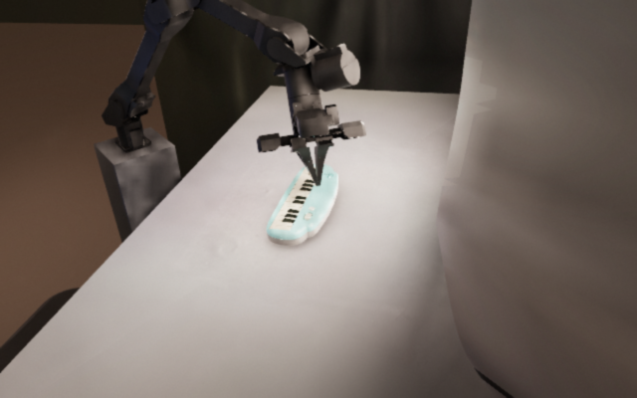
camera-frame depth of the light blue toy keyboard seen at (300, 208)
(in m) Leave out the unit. 0.929
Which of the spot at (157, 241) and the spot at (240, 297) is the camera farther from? spot at (157, 241)
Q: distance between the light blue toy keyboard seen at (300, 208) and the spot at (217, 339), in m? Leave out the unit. 0.295
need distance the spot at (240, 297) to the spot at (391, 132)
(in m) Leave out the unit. 0.603
